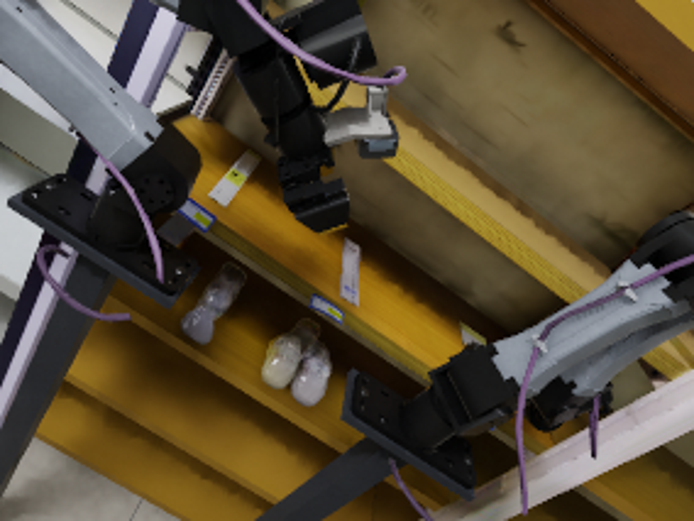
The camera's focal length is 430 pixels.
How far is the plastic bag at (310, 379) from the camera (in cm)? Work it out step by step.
True size: about 13.1 cm
Endpoints: (302, 405), (322, 345)
Size in the image = sqrt((322 - 302)^2 + (405 - 345)^2) = 63 px
Depth = focal length * true size / size in the image = 430 * 13.1 / 63 = 89.4 cm
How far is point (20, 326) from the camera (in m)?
0.852
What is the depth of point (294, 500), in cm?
70.8
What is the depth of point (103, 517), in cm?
113.7
